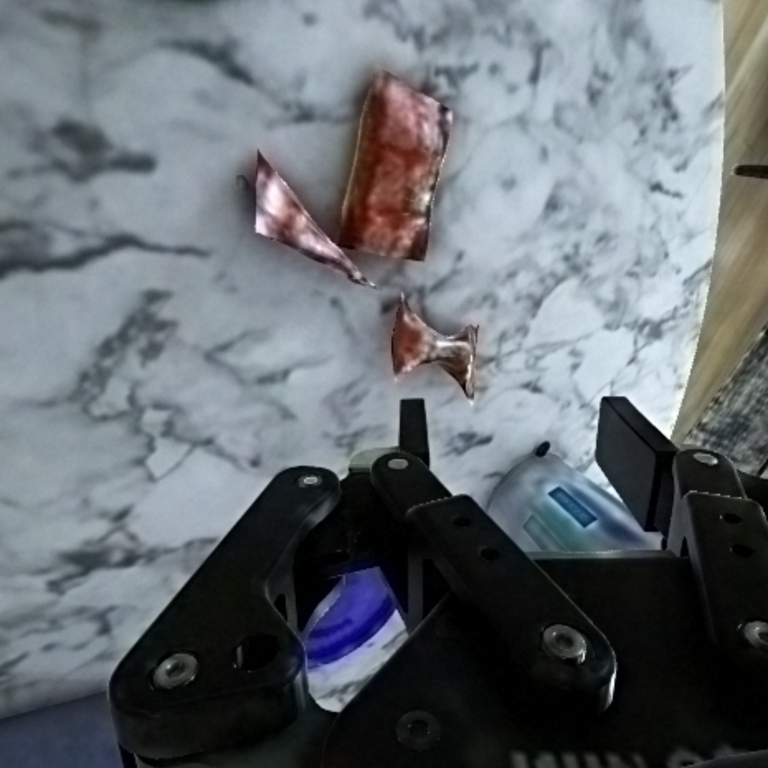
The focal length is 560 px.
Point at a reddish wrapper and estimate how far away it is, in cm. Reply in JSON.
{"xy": [388, 175], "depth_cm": 20.7}
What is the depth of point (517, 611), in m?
0.075
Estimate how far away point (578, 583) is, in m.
0.089
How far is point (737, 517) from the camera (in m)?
0.094
